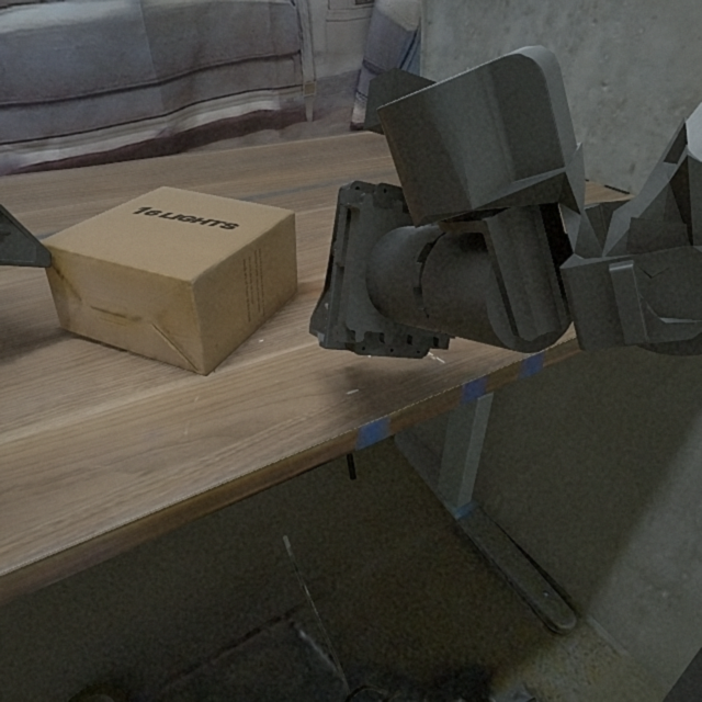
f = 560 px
How far apart, point to point, are pixel [167, 451] and the cardboard packing box @ [216, 267]?
(A) 23 centimetres
(B) 14 centimetres
(C) 37 centimetres
Answer:
B
From this vantage point, how far off is the cardboard packing box @ [216, 267]?
(A) 113 centimetres
(B) 42 centimetres
(C) 69 centimetres
Answer:
B
At what distance from the camera does pixel [324, 472] appear?
(A) 83 centimetres
(B) 153 centimetres
Answer:
B
Pixel [381, 55] closer than pixel [167, 451]?
(A) No
(B) Yes
Answer:
A
Give me the range from the camera to pixel [312, 500].
(A) 90 centimetres
(B) 145 centimetres
(C) 372 centimetres
(D) 232 centimetres
Answer:
B
Estimate depth: pixel [343, 131].
(A) 60 centimetres
(B) 113 centimetres
(C) 32 centimetres
(D) 17 centimetres
Answer:
B
Guess how far pixel [584, 626] is from the lens.
(A) 205 centimetres
(B) 69 centimetres
(C) 119 centimetres
Answer:
C
